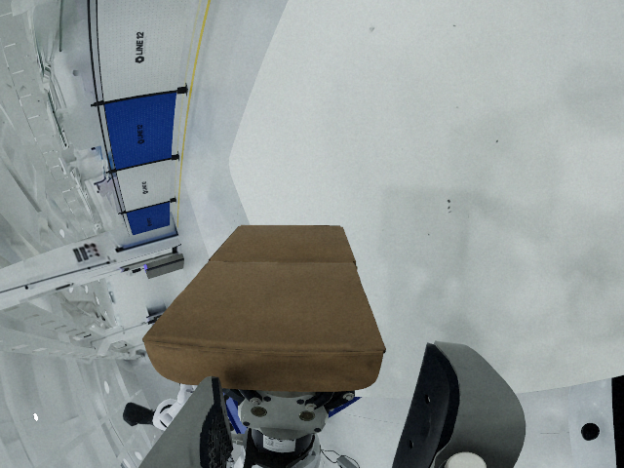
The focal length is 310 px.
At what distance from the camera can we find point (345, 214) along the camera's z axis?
1.374 ft

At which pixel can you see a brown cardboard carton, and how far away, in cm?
[289, 315], 10.7 cm

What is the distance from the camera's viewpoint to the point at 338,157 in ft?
1.312

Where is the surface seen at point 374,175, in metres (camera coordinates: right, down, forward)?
(0.073, -0.068, 0.354)

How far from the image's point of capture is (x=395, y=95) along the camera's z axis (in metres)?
0.296

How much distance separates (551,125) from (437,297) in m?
0.210

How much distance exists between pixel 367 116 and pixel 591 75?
24.2cm

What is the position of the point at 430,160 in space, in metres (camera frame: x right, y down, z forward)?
(0.115, -0.071, 0.285)

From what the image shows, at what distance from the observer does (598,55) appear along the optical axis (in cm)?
12.7

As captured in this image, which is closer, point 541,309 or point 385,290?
point 541,309

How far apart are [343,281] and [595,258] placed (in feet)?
0.664

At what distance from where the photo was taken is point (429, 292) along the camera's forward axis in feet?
1.071

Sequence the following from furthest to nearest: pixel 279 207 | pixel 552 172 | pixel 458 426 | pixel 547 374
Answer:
pixel 279 207, pixel 547 374, pixel 552 172, pixel 458 426

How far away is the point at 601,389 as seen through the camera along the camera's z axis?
0.403m

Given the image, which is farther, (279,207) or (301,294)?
(279,207)

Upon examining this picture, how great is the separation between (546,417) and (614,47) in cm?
127.5

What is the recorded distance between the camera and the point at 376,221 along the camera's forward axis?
37.1 centimetres

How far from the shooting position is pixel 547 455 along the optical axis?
79.6cm
